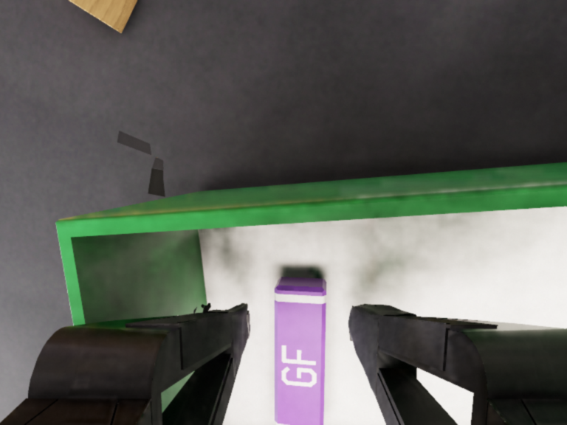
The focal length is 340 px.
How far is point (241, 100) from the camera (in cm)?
14.9
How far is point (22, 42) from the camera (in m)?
0.159
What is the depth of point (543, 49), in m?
0.131
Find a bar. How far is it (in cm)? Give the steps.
Position in the image: (296, 305)
Endpoints: (274, 350), (325, 350)
Size in the image = 325 - 274 = 51 px
Actual size ≈ 2.0 cm
Distance from the camera = focal length * actual size / size in the image = 340 * 2.0 / 51 = 13.3 cm
